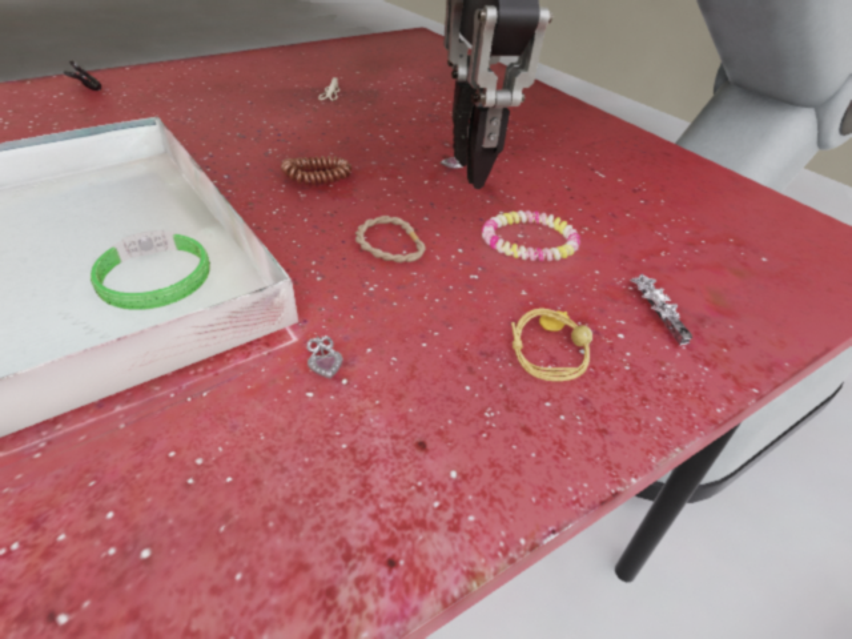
Prompt: To grasp the yellow hair tie @ column 579, row 337, what opening width is needed? Give it in cm.
Response: 4.8

Prompt: Can you tell how far the pink yellow spiral hair tie @ column 574, row 241 is from the camera? Give it in cm.
Response: 42.9

Prompt: nearer the camera? the green bangle @ column 105, row 265 or the silver heart jewelry @ column 329, row 368
Response: silver heart jewelry

Prompt: Which one's nearer, the yellow hair tie @ column 579, row 337 or the brown spiral hair tie @ column 286, row 165?
Response: yellow hair tie

